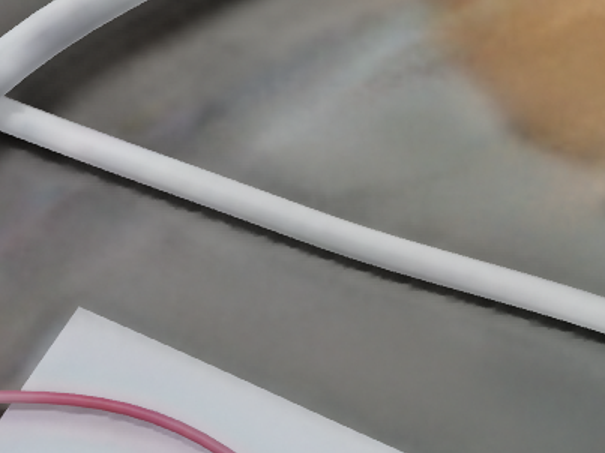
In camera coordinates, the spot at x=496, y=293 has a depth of 28 centimetres.
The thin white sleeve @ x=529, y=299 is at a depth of 28 centimetres.
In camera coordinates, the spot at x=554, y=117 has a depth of 30 centimetres.
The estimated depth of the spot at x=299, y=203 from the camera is 29 centimetres.
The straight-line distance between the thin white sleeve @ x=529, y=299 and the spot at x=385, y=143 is 3 centimetres.
